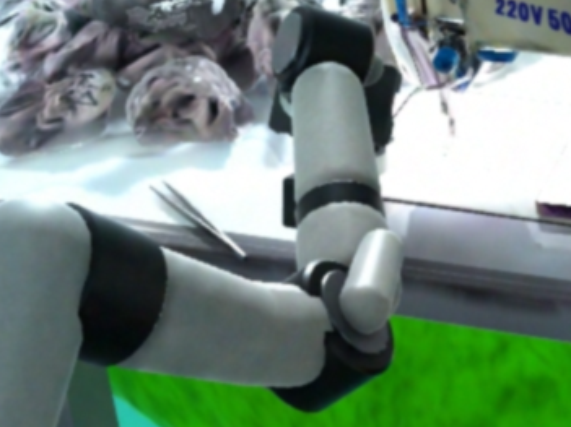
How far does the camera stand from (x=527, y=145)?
7.423 ft

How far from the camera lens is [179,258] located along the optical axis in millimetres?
1630

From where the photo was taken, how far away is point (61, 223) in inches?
61.05

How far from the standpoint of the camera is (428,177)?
2240 mm

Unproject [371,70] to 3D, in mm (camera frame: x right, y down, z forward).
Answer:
(64, -107, 1971)

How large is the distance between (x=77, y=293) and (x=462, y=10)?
0.687 metres

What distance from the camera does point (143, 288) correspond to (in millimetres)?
1581

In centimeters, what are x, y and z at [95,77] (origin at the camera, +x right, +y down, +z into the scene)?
(-16.9, -12.1, 234.7)

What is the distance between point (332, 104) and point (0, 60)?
58.1 centimetres

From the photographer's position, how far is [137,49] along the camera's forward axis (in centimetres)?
237.3

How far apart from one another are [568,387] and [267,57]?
25.37 inches

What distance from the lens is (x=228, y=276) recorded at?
166.4 cm

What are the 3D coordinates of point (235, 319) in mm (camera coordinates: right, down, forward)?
(-32, 66, 1646)

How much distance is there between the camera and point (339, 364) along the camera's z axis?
1.723 meters

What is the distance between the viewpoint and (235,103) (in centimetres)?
234.8
